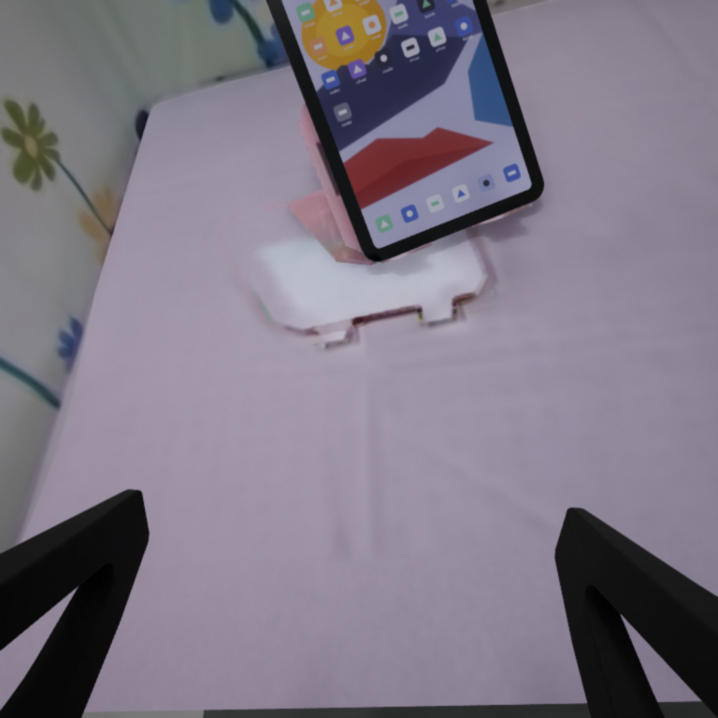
If I'm looking through this camera, how far away is the spot at 365,54? Give it in mm.
Answer: 341
What's the z-distance of the spot at 478,185 from the camera? Give it in mm.
Answer: 357
If you measured straight from the spot at 696,601 to the spot at 481,189 with a ruler, what would you get? Give it in mm.
Answer: 330
Tell me which of the spot at 481,189 and the spot at 696,601 sits nearer to the lens.
Answer: spot at 696,601
What's the distance between the spot at 365,54 and the spot at 399,60? Give it in mm.
Answer: 24
Compare the spot at 130,508 with the spot at 399,60: which one is closer to the camera?
Answer: spot at 130,508
Checking: how far is the spot at 455,55 from my camera right now? Give it in mm.
Answer: 344
